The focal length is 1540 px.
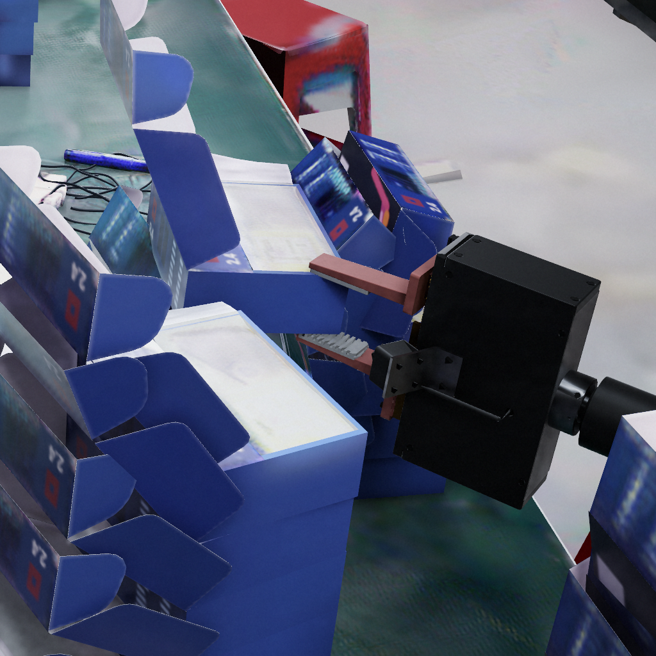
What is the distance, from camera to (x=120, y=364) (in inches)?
26.23

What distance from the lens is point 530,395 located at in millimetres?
884

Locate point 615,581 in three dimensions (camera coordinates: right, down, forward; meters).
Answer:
(0.111, 0.098, 0.593)

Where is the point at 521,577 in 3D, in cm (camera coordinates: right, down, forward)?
(14.7, 19.0, 116.9)

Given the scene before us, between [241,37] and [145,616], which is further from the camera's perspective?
[241,37]

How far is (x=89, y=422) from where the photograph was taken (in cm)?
68.4

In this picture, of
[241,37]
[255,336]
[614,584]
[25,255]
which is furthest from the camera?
[241,37]

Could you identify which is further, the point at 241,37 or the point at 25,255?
the point at 241,37

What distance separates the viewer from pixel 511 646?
110.1 cm

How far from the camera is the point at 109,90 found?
1.893 meters

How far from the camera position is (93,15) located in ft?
6.934

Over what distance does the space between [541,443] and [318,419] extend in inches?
6.37

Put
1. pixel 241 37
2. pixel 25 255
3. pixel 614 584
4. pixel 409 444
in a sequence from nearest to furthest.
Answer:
pixel 614 584
pixel 25 255
pixel 409 444
pixel 241 37

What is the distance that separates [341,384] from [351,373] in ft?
0.041

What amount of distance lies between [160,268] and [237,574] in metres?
0.266

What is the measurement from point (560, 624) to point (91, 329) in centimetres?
23.4

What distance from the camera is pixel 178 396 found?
69.5 cm

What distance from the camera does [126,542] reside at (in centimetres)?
72.4

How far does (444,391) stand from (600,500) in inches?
12.81

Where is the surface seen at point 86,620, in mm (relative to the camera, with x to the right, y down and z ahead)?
(-115, 139, 731)

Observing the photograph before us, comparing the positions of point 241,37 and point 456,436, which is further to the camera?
point 241,37

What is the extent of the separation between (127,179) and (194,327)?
84.4 centimetres

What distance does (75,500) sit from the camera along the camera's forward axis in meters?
0.702
